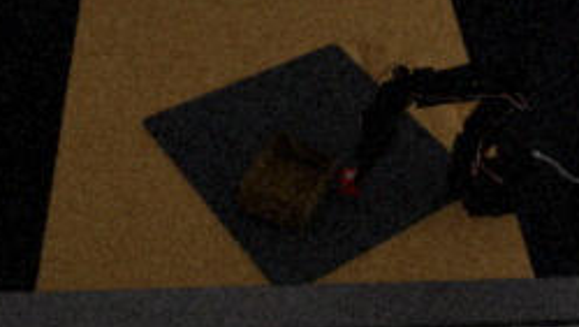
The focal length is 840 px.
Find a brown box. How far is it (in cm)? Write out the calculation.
Position in the image: (288, 165)
Edges: (252, 165), (321, 197)
Size in pixels = sqrt((321 - 252)^2 + (197 - 165)^2) = 76 px
Physical size ≈ 11.3 cm
Distance from the camera = focal length * physical size / size in pixels = 840 * 11.3 / 76 = 124.9 cm
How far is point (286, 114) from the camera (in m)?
1.385
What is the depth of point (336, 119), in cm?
139.5
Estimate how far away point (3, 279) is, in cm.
194.8
